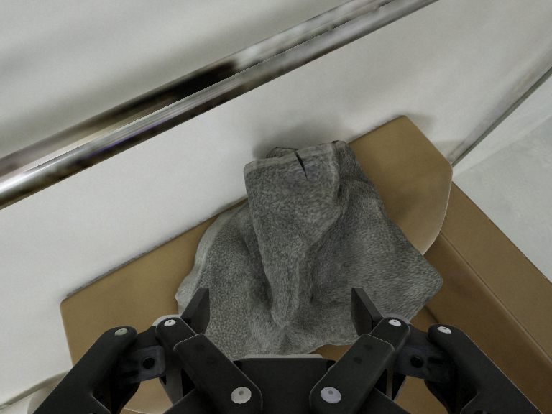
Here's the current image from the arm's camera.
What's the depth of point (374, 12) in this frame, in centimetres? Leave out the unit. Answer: 12.9
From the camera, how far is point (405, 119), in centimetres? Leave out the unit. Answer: 42.2
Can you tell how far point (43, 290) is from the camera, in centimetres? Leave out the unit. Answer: 32.1
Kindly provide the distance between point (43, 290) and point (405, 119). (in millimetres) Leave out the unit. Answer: 534
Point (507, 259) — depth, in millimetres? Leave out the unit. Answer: 480
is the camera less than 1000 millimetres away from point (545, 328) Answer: Yes.
